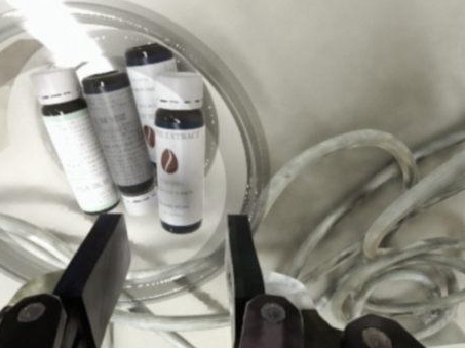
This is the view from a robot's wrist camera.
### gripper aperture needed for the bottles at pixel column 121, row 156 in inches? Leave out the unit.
0.9

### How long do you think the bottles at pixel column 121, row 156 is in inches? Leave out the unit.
2.6

